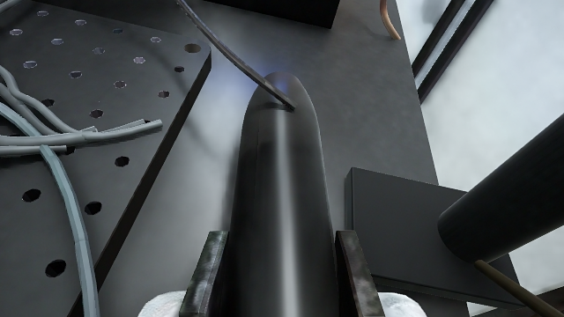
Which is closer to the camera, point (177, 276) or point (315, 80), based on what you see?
point (177, 276)

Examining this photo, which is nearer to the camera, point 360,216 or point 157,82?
point 360,216

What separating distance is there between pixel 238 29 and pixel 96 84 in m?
0.13

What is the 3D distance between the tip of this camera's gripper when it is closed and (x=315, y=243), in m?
0.02

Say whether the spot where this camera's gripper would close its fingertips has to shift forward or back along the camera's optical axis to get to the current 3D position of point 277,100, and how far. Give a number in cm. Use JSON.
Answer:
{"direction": "forward", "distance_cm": 2.3}

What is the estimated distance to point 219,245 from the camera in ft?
0.33

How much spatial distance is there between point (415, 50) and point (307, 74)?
69.4cm

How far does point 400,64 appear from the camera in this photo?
26.8 cm

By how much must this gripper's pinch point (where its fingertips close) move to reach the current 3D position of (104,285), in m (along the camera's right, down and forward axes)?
(-0.071, 0.016, 0.006)

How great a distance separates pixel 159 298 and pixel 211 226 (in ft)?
0.20

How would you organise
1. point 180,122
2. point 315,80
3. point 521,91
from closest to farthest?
1. point 180,122
2. point 315,80
3. point 521,91

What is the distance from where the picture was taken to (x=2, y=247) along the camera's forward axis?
0.11 m

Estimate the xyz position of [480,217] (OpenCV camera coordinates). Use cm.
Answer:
(8.5, 2.5, 12.8)

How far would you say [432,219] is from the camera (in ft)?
0.51

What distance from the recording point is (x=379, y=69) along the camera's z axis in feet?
0.84

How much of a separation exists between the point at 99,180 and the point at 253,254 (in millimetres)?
86

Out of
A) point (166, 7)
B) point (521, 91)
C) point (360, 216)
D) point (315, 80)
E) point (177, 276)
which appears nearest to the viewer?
point (177, 276)

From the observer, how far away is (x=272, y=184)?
107mm

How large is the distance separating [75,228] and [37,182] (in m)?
0.03

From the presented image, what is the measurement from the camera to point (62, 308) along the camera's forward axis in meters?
0.10

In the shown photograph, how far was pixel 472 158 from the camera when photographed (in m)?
0.69

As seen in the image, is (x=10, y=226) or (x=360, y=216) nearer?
(x=10, y=226)

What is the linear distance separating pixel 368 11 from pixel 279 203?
30.0cm

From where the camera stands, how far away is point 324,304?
84mm

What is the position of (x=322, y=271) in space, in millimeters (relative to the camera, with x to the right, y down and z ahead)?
(12, 34, 90)

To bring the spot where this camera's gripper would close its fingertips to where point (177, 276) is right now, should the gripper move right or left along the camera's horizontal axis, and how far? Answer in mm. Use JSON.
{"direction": "left", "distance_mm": 44}

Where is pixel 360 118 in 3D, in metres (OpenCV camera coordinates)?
(0.056, -0.028, 0.213)
